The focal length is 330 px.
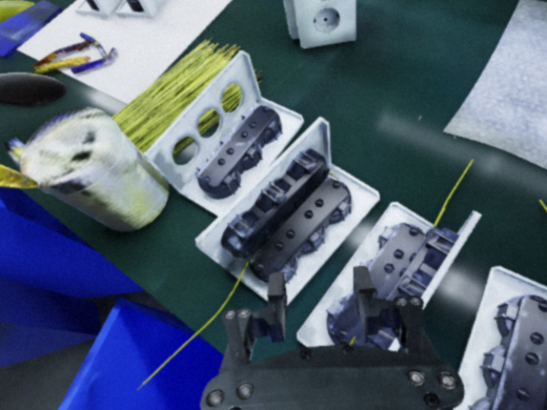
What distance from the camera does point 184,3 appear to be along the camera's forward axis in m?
0.65

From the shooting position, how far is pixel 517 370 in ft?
0.84

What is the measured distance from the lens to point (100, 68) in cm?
61.1

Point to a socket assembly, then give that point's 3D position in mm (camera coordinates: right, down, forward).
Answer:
(252, 129), at (-25, -98, 439)

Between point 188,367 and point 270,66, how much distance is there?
69.6 centimetres

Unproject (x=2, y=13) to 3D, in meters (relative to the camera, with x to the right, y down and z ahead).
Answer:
(-0.556, -0.397, 0.749)

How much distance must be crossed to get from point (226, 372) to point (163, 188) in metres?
0.35

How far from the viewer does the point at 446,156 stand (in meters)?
0.39

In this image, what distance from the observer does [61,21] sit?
2.326 feet

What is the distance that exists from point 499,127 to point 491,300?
0.22 metres

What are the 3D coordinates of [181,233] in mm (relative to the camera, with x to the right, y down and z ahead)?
(-113, 37, 425)

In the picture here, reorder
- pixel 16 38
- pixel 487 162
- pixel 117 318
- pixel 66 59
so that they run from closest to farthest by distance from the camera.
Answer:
pixel 487 162 → pixel 117 318 → pixel 66 59 → pixel 16 38

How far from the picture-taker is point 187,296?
0.39m

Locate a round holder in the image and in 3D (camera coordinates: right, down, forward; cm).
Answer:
(104,158), at (-16.5, -4.6, 34.5)

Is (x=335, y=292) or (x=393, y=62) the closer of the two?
(x=335, y=292)

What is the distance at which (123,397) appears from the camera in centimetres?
61.0

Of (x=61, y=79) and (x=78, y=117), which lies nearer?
(x=78, y=117)

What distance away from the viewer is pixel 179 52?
1.929 ft

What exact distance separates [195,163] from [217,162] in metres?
0.04
